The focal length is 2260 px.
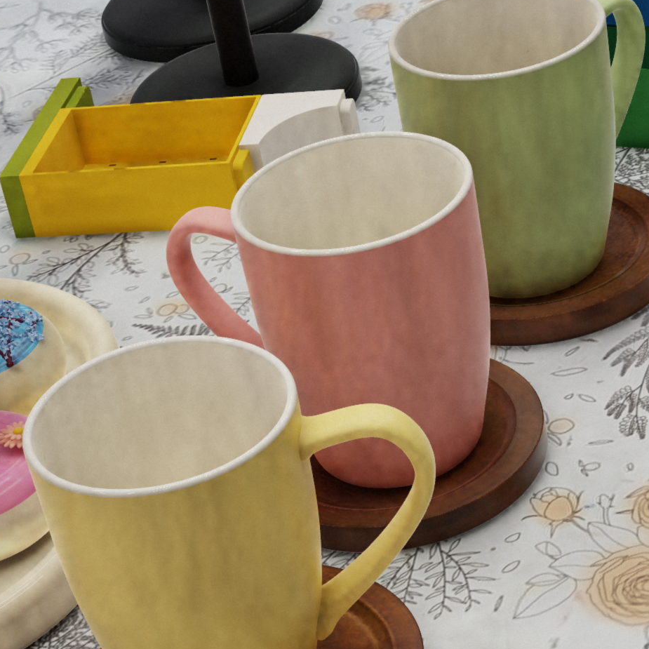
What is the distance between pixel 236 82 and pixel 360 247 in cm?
36.7

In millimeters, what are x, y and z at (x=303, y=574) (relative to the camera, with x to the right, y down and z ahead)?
(-6, 74, 672)

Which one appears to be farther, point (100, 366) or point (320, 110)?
point (320, 110)

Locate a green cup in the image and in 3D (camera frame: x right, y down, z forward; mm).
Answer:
[546,102], at (80, -81, 818)

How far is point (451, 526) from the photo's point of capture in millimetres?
767

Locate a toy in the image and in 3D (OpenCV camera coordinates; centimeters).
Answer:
(82, 95), at (-11.3, -10.7, 105.7)

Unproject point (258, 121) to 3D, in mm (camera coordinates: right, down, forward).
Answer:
(-29, -89, 995)

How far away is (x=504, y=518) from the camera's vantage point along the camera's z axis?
775 millimetres

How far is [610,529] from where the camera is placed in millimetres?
760

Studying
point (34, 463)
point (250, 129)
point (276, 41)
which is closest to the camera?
point (34, 463)

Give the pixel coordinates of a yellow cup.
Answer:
(213, 508)

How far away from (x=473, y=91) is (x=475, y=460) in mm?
134

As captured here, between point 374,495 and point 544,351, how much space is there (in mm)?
112

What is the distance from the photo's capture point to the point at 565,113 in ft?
2.702

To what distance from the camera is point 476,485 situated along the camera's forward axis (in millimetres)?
774

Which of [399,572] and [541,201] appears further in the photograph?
[541,201]

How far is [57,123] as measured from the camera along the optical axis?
1.029 metres

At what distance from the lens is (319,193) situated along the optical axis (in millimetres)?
796

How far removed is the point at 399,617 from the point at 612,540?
3.26 inches

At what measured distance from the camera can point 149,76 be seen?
1105 millimetres
